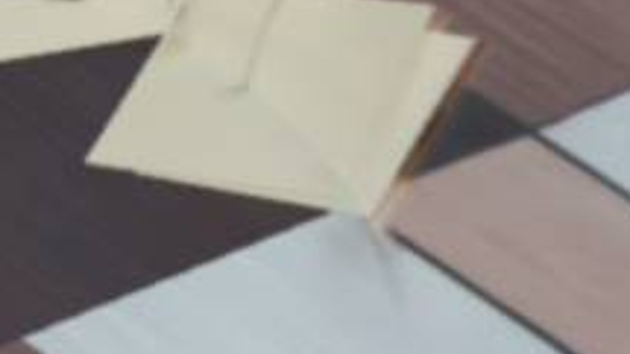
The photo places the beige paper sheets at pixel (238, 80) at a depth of 4.41 m.
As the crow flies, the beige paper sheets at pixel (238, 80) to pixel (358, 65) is 0.10 m.
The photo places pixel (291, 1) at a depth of 4.52 m.
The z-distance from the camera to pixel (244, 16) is 4.50 m.
